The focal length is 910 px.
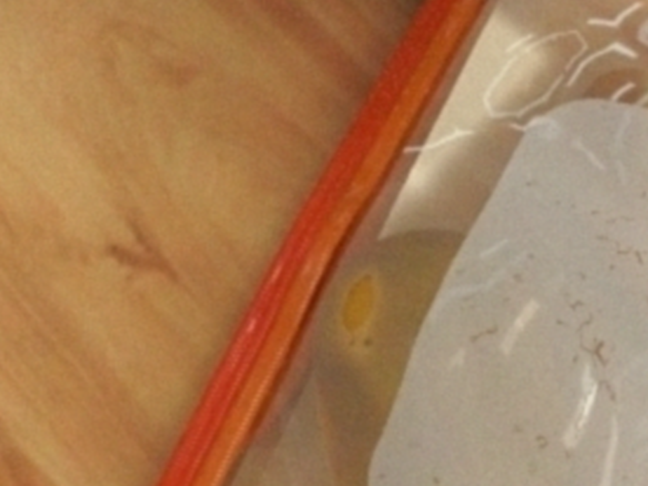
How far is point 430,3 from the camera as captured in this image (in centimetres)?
23.1

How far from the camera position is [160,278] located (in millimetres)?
247

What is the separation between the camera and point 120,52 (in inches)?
10.27

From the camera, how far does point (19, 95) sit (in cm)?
26.2

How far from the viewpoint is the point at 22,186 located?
0.843 feet

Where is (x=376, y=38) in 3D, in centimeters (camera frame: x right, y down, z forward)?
(1.5, -5.7, 25.1)

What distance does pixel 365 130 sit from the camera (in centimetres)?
21.8

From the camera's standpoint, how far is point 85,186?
254 mm

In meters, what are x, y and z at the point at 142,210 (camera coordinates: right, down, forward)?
(-0.051, -0.009, 0.251)

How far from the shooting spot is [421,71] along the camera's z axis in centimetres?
22.4

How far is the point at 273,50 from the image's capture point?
10.03 inches

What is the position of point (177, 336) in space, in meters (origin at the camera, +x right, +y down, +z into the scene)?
(-0.039, 0.024, 0.243)
